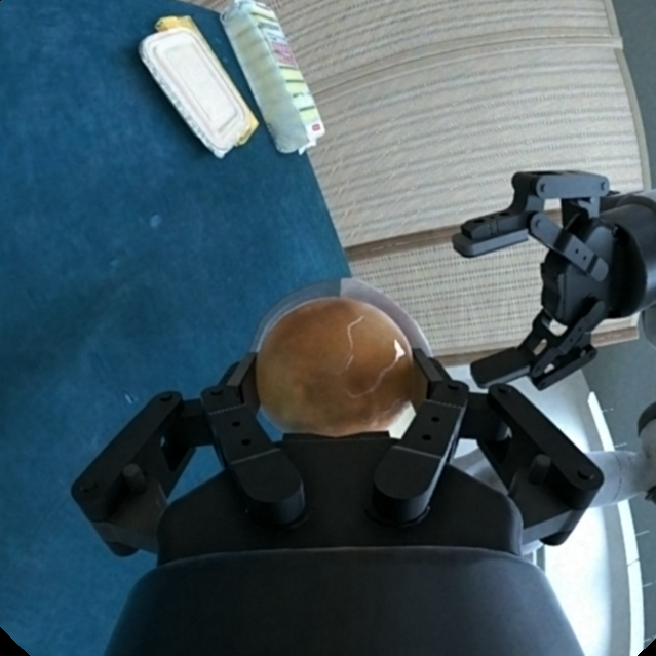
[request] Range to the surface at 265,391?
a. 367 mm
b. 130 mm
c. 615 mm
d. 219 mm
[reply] b.
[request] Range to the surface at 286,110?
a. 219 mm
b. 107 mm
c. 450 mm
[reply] c.
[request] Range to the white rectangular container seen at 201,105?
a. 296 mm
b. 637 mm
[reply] a.
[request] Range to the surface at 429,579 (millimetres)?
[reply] 23 mm
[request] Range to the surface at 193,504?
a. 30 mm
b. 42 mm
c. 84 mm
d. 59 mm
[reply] d.
